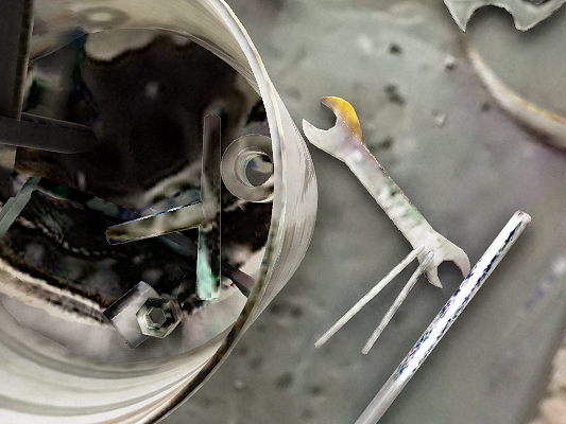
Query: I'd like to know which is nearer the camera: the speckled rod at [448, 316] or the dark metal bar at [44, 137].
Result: The dark metal bar
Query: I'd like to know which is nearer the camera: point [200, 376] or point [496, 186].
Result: Point [200, 376]
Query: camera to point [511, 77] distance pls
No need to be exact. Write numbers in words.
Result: Twenty-eight centimetres
